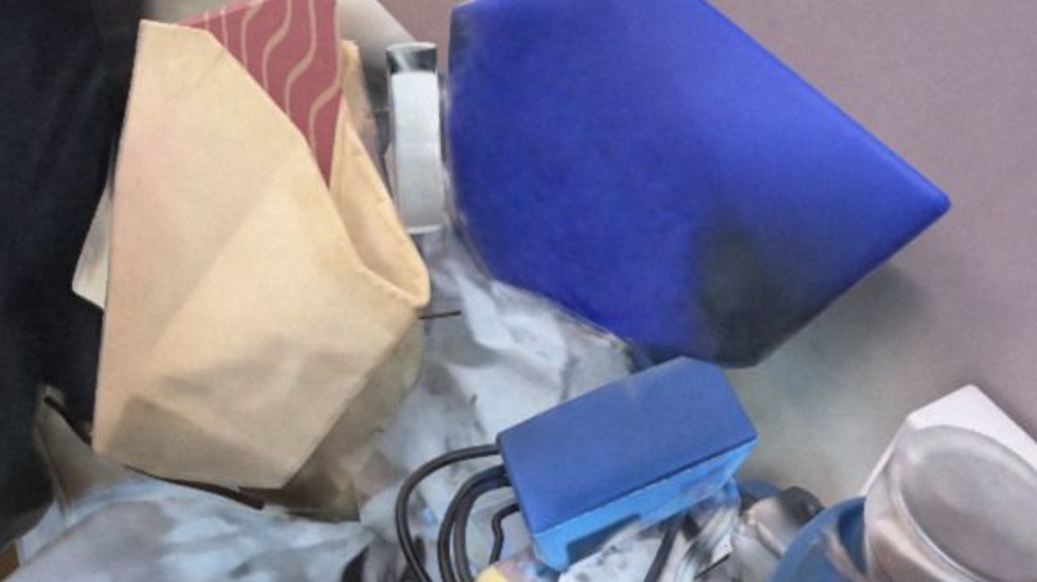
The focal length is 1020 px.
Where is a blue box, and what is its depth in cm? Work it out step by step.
Position in the image: (648, 468)
Edge pixels: (529, 534), (749, 452)
Span in pixels = √((749 − 529)² + (534 − 452)²) = 235 px
Actual span ≈ 10.7 cm
Depth = focal length × actual span ÷ span in pixels = 1020 × 10.7 ÷ 235 = 46.4 cm
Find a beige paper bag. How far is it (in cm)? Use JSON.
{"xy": [226, 205], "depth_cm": 46.7}
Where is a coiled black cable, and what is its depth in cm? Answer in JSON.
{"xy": [411, 556], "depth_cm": 45.2}
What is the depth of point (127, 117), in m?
0.52
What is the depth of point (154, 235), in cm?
50.7
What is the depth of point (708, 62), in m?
0.47
